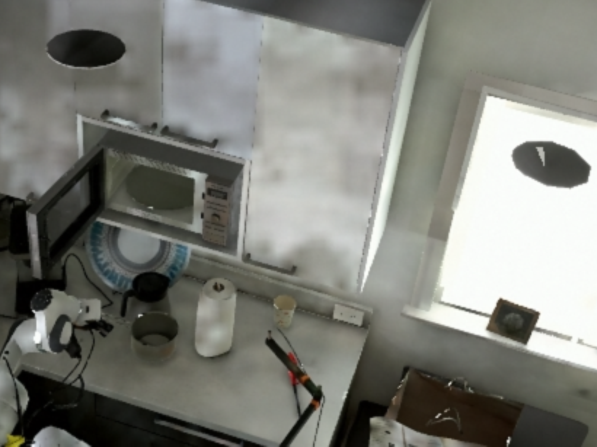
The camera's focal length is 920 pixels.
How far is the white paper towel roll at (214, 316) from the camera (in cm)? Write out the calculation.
Physical size ≈ 13.6 cm
Endpoints: (196, 315), (234, 319)
Apparent size = √((234 - 196)² + (319 - 315)²) = 38 px
Distance from the camera = focal length × physical size / apparent size = 920 × 13.6 / 38 = 329.3 cm
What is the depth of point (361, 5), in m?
2.679
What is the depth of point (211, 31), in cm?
261.5
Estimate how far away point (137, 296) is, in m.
3.372
